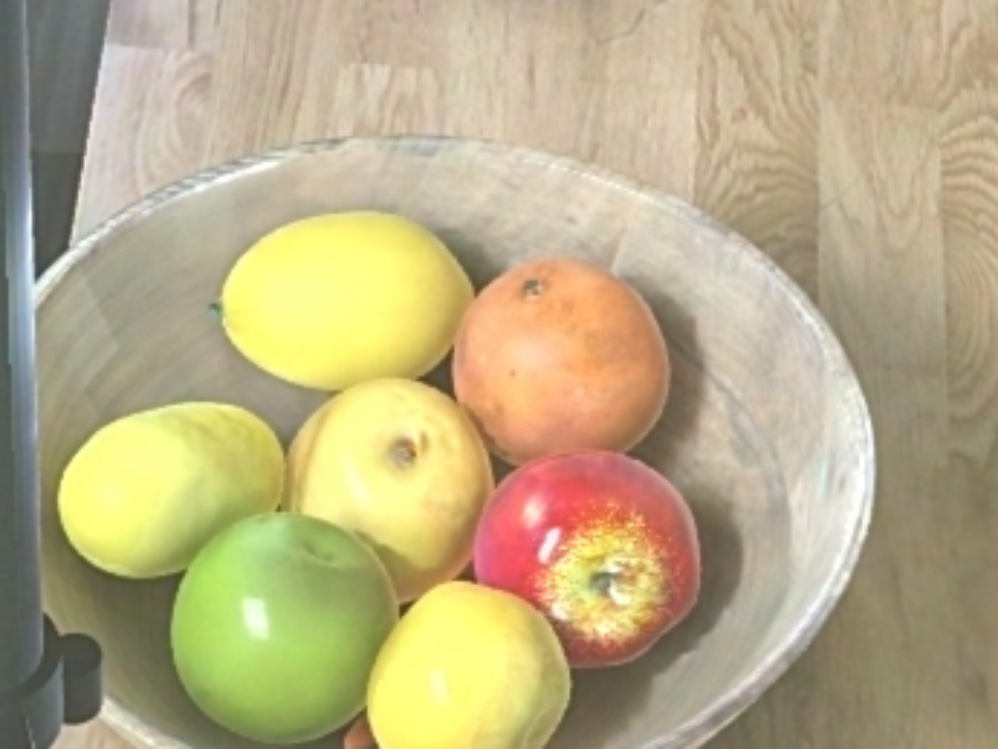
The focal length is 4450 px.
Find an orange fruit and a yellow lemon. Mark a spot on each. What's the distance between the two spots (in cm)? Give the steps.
Orange fruit: at (582, 331), depth ≈ 158.7 cm
Yellow lemon: at (351, 331), depth ≈ 159.9 cm
Offset in the image plane ≈ 8.4 cm
Depth offset = 159.9 - 158.7 = 1.2 cm
Straight-line distance = √(offset in the image plane² + depth offset²) = √(8.4² + 1.2²) = 8.5 cm
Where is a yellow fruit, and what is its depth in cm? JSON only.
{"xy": [461, 646], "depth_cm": 149.9}
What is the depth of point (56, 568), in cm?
154.2
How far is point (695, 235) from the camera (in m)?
1.642
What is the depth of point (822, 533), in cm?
155.4
